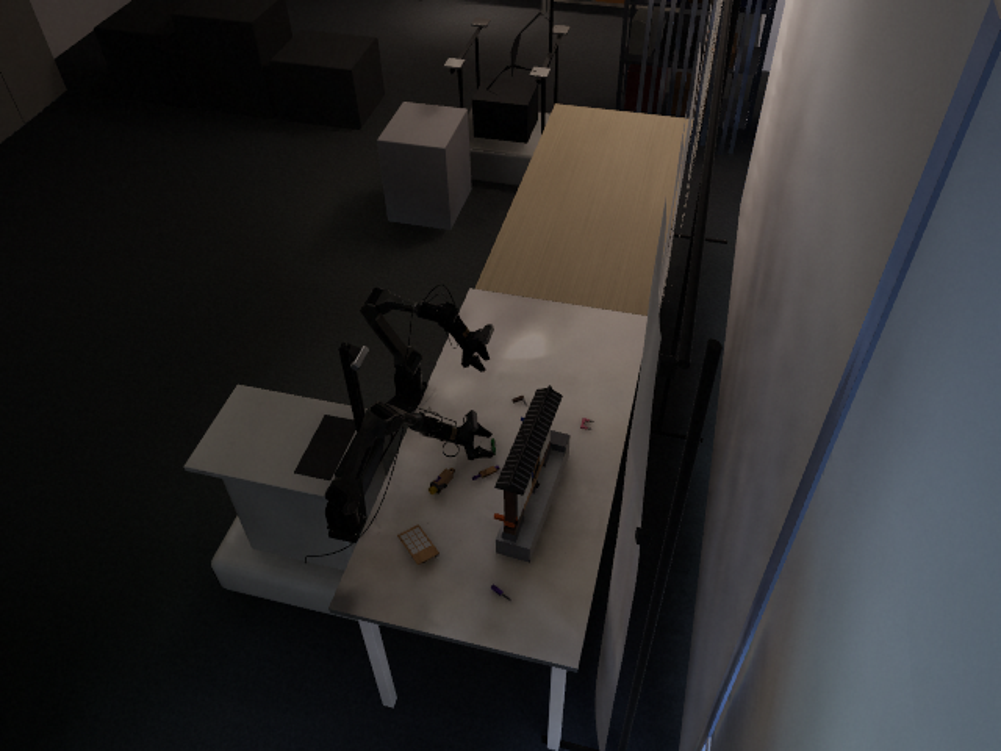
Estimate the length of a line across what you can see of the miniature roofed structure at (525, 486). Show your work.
Physical size ≈ 51.5 cm
Endpoints: (501, 553), (560, 394)
Apparent size = sqrt((560 - 501)^2 + (553 - 394)^2) = 170 px
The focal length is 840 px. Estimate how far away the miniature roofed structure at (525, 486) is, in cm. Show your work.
Distance = focal length * physical size / apparent size = 840 * 51.5 / 170 = 254.5 cm
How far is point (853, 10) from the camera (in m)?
1.862
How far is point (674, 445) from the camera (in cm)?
381.6
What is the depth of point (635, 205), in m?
3.833
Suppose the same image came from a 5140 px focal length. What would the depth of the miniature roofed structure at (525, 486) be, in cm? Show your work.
Distance = focal length * physical size / apparent size = 5140 * 51.5 / 170 = 1557.1 cm
